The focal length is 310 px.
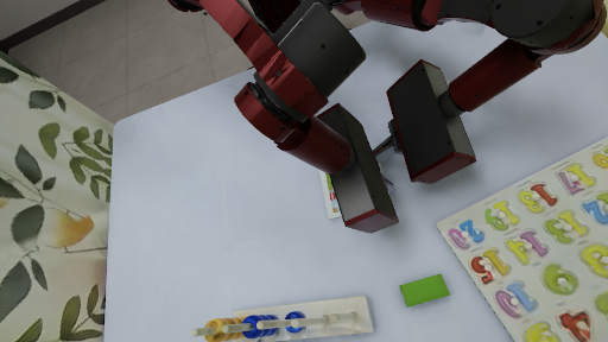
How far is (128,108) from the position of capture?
6.387ft

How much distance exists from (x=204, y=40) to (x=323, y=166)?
1.99 meters

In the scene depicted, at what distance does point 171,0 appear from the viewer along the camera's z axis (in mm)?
289

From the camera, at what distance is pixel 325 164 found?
1.107ft

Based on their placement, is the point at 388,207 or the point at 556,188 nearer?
the point at 388,207

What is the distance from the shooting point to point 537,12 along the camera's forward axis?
0.25 metres

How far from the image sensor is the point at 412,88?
450 mm

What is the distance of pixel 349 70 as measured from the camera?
24.7 cm

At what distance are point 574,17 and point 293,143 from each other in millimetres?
254

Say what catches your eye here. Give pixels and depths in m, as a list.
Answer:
- number peg puzzle board [570,263]: 0.408 m
- green block [417,289]: 0.435 m

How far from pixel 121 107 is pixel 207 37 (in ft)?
2.31

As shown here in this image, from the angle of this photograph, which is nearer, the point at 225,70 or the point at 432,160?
the point at 432,160

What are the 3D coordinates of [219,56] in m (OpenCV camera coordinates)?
(-0.522, -0.705, 1.917)

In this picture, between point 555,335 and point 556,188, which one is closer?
point 555,335

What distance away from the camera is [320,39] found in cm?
22.8

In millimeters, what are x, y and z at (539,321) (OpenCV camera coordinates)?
(296, 189, 392)

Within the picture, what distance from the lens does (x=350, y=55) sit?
0.23 m

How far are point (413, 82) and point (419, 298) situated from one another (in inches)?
11.98
